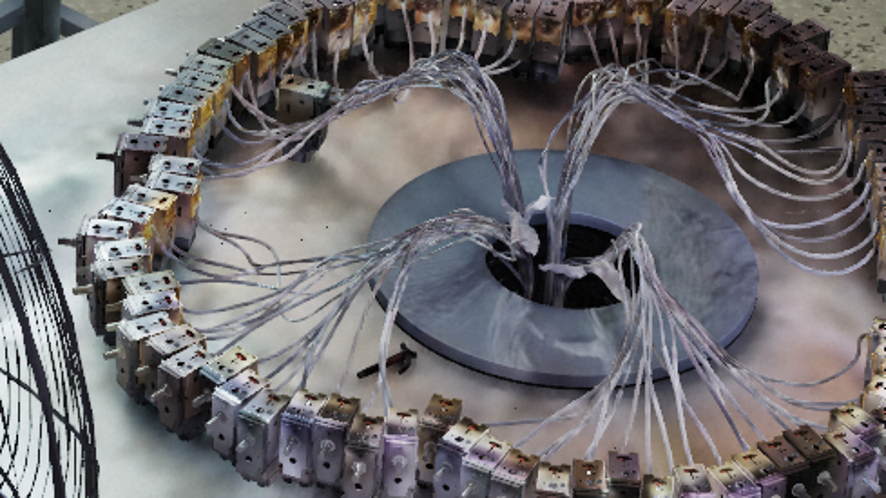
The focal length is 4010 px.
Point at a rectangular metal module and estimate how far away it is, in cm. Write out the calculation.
Pixel: (207, 373)
Opposite edges: (192, 405), (248, 354)
Span in the image = √((248 - 192)² + (405 - 354)²) = 76 px
Real span ≈ 5.8 cm
Depth = focal length × real span / span in the image = 4010 × 5.8 / 76 = 306.0 cm
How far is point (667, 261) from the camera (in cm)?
312.8
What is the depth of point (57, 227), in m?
3.150
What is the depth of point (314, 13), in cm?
332.5
